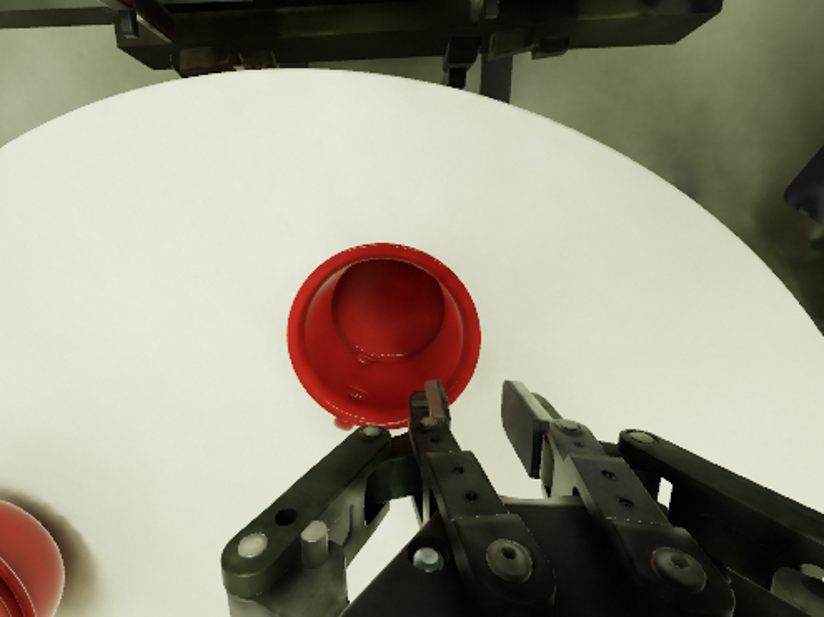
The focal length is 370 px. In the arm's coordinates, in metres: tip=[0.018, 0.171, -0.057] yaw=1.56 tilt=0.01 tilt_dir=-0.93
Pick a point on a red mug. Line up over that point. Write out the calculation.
Red mug: at (393, 296)
Spot straight below the gripper: (464, 386)
Gap right in the picture ≈ -0.035 m
Gap up in the picture ≈ 0.030 m
Picture right, in the arm's axes = (cos(yaw), sin(yaw)) = (cos(1.56), sin(1.56)) = (0.011, 1.000)
Picture up, in the arm's axes = (-sin(yaw), cos(yaw)) = (-1.000, 0.011)
Move = gap right × picture right + gap up × picture up = -0.035 × (0.011, 1.000) + 0.030 × (-1.000, 0.011) = (-0.030, -0.035) m
Target = tip + move = (0.018, 0.171) + (-0.030, -0.035) = (-0.012, 0.136) m
Distance to move = √((-0.030)² + (-0.035)²) = 0.046 m
Lined up already (within 0.02 m)? 0.046 ≥ 0.02, so no
